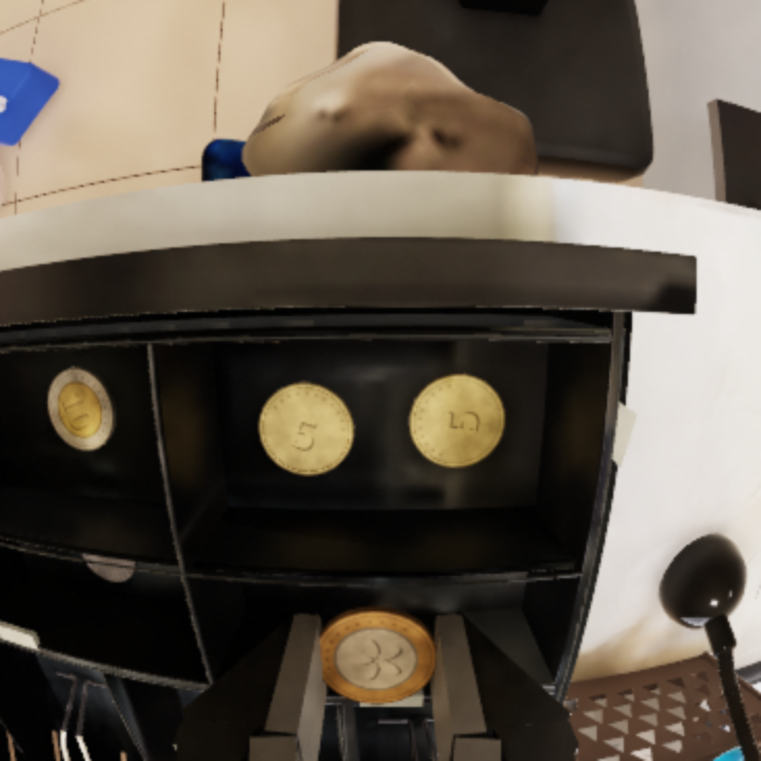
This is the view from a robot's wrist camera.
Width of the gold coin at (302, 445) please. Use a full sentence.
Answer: The width across the gold coin at (302, 445) works out to 27 mm.
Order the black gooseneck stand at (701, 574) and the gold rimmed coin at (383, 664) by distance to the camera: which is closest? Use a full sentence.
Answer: In the comparison between the black gooseneck stand at (701, 574) and the gold rimmed coin at (383, 664), the closer to the camera is the gold rimmed coin.
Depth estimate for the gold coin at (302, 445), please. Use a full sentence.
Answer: The depth at the gold coin at (302, 445) is 134 mm.
